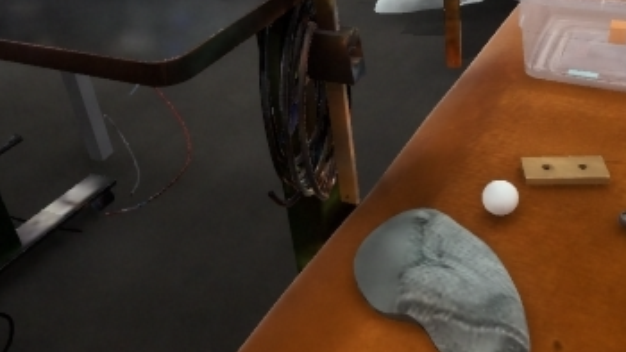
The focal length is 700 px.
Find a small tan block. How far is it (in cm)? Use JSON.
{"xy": [535, 168], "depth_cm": 77.3}
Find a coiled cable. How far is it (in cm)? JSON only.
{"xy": [285, 72], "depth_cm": 54.0}
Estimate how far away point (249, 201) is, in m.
1.576
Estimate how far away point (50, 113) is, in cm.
209.1
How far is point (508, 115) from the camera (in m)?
0.895
